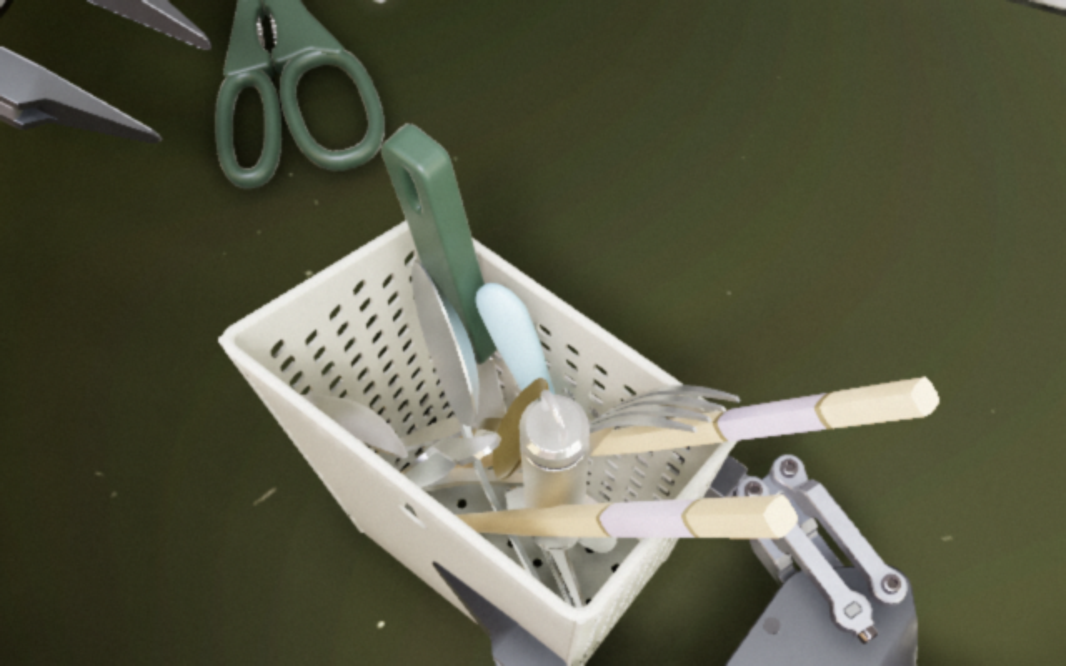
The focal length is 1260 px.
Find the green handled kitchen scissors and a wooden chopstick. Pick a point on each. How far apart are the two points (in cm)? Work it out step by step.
Green handled kitchen scissors: pixel (300, 55), depth ≈ 54.9 cm
Wooden chopstick: pixel (883, 405), depth ≈ 27.8 cm
Gap in the image plane ≈ 22.6 cm
Depth gap = 54.9 − 27.8 = 27.1 cm
Total distance = √(gap in the image plane² + depth gap²) = √(22.6² + 27.1²) = 35.3 cm
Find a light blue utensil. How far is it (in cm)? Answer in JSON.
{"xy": [515, 352], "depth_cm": 37.6}
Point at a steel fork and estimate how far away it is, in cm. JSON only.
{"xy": [648, 398], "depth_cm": 33.7}
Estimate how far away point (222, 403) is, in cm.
49.1
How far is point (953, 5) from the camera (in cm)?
56.8
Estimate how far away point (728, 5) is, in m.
0.570
